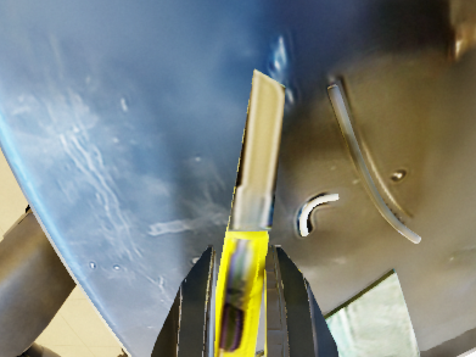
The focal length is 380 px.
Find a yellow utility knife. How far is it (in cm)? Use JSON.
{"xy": [240, 323], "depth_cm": 12.3}
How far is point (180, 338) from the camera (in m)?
0.083
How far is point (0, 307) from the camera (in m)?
0.291
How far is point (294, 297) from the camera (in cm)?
9.3
